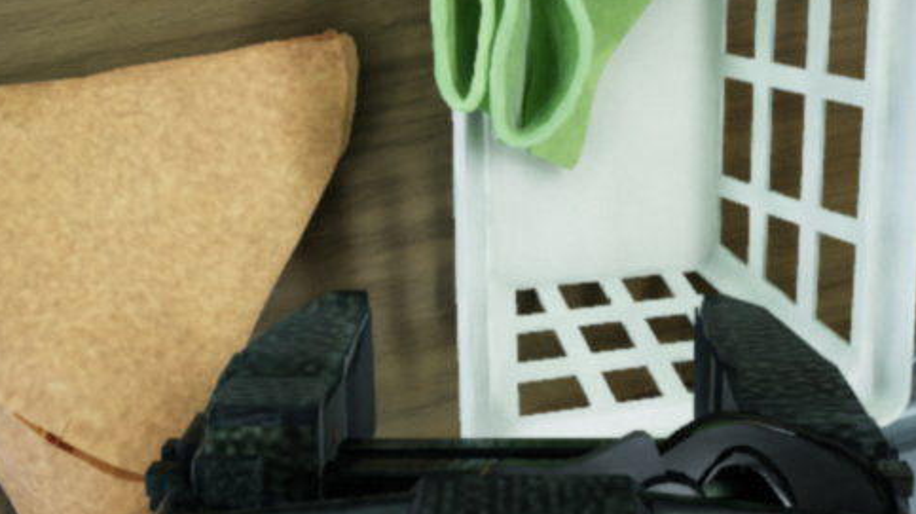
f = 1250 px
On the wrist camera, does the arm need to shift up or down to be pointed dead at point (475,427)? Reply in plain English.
Down, as the camera sees it.
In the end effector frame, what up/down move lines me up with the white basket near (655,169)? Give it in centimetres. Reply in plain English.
Target offset 0.9 cm up.
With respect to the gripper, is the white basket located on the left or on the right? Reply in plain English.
Confirmed: right.
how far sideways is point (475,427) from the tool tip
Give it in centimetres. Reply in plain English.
1.3 cm left to line up with point (475,427).
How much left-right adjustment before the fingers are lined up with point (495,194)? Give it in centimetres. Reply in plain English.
1.0 cm left or so.
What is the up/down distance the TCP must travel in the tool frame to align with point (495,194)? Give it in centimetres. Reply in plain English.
About 0.5 cm up.
